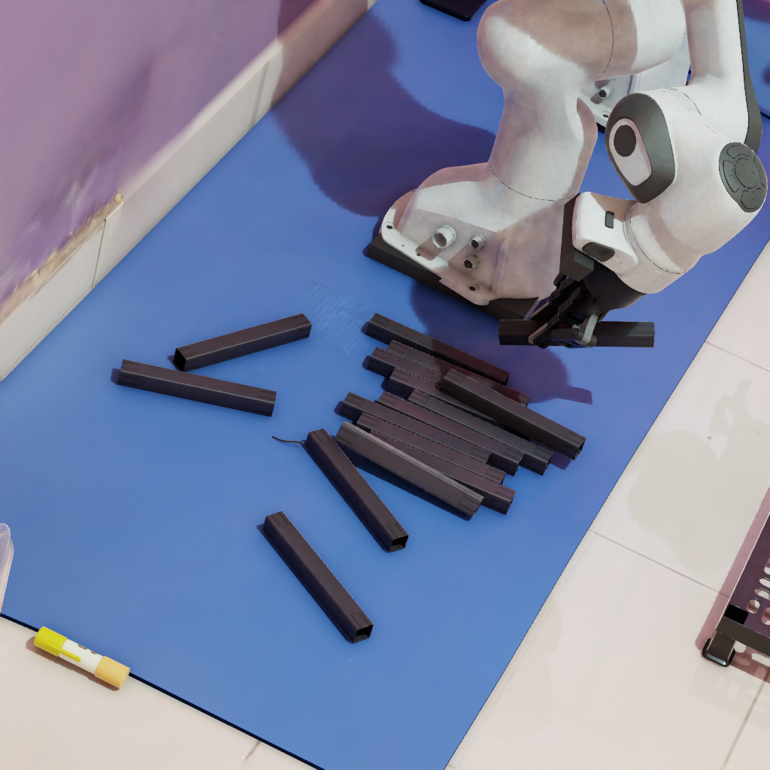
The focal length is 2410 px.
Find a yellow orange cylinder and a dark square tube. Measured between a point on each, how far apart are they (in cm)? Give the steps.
Yellow orange cylinder: at (110, 668), depth ≈ 226.5 cm
Dark square tube: at (153, 377), depth ≈ 257.7 cm
Offset across the image ≈ 27.4 cm
Depth offset = 257.7 - 226.5 = 31.2 cm
Straight-line distance = √(offset across the image² + depth offset²) = √(27.4² + 31.2²) = 41.5 cm
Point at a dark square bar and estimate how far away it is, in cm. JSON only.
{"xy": [359, 405], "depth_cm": 261.8}
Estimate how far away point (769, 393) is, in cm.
284.4
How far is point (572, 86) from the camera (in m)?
2.637
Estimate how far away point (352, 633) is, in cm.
237.5
